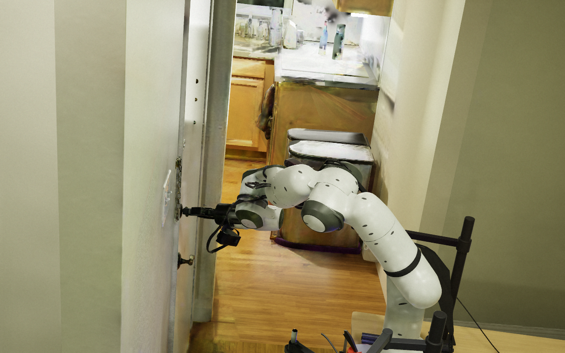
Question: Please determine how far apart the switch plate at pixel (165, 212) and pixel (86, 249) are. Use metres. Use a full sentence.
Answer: The distance from the switch plate at pixel (165, 212) to pixel (86, 249) is 0.64 m.

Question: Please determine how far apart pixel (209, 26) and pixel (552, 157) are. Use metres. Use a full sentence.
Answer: The distance from pixel (209, 26) to pixel (552, 157) is 1.76 m.

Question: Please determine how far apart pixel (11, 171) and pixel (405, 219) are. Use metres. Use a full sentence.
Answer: The distance from pixel (11, 171) to pixel (405, 219) is 2.48 m.

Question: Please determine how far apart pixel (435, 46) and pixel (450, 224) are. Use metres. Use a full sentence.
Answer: The distance from pixel (435, 46) to pixel (450, 224) is 0.90 m.

